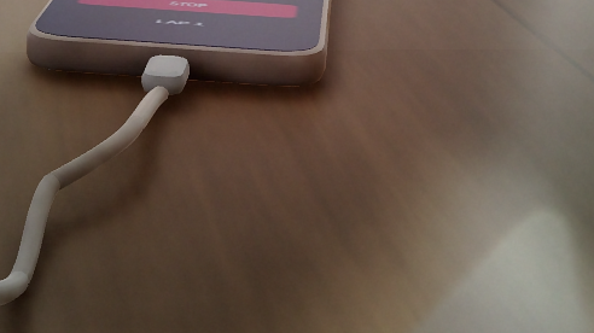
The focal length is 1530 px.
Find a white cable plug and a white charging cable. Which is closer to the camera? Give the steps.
White cable plug: pixel (176, 74), depth ≈ 36.0 cm
White charging cable: pixel (16, 280), depth ≈ 25.3 cm
Compare the depths: 25.3 < 36.0
Closer: white charging cable
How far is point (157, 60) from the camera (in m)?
0.368
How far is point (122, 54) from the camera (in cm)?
37.6
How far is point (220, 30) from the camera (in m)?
0.388
